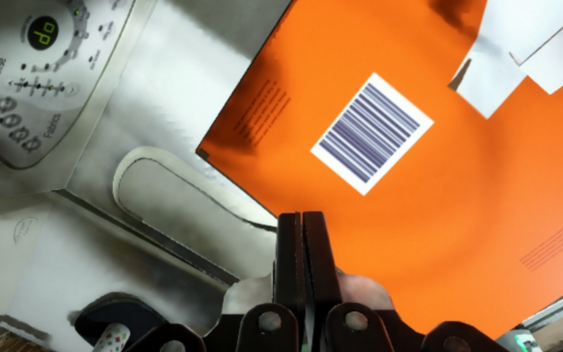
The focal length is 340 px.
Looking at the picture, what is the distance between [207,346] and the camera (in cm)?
7.1

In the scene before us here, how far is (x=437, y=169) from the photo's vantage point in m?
0.14

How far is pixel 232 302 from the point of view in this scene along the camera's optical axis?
82 mm

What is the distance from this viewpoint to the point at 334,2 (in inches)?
4.97

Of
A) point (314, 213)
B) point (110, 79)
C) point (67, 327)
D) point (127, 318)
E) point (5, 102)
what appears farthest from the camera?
point (67, 327)

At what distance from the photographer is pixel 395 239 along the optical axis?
5.80 inches

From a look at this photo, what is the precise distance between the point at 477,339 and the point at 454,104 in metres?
0.09

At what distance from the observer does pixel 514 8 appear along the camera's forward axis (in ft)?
0.37

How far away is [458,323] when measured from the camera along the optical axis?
70 mm

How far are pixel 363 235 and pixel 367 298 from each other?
0.231ft

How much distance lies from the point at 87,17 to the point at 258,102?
29.0cm

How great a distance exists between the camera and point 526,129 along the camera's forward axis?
12.3 centimetres

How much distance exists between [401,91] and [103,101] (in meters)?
0.41

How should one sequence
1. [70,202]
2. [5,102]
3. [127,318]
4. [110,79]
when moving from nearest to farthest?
[5,102]
[110,79]
[70,202]
[127,318]

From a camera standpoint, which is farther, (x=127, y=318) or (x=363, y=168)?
(x=127, y=318)

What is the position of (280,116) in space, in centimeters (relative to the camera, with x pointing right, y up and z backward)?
(-0.1, 2.5, -14.4)

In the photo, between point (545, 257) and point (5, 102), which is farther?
point (5, 102)

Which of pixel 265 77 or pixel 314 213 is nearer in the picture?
pixel 314 213

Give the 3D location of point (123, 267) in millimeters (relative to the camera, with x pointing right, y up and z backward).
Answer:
(-255, -148, -556)

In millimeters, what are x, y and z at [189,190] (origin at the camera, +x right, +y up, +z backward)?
(-126, -20, -470)

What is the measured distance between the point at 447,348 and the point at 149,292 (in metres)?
0.59

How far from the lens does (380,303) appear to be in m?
0.08

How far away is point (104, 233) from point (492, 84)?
0.54 meters
